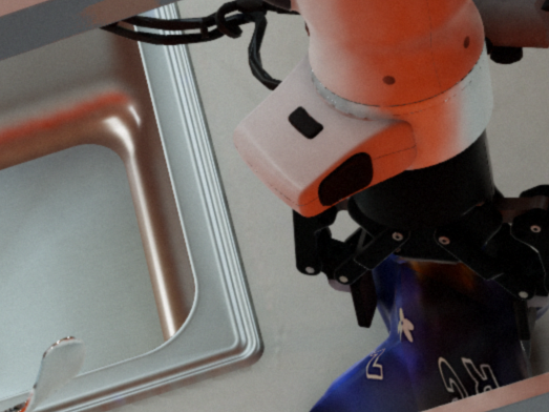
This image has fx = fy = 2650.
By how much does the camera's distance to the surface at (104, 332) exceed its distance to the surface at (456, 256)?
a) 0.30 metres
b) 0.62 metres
a) 0.30 metres

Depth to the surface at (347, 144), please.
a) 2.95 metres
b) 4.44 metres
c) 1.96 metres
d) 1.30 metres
d) 1.30 metres

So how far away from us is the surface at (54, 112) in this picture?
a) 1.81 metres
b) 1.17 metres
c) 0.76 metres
a) 1.81 metres

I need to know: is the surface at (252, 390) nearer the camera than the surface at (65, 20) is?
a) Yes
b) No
b) No

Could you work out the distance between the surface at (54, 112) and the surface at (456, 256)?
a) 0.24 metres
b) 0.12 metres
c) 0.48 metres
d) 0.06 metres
c) 0.48 metres

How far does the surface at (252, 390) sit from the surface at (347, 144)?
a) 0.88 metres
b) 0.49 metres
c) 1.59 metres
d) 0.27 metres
d) 0.27 metres

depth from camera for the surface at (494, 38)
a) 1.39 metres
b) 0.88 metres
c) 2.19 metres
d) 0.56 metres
a) 1.39 metres

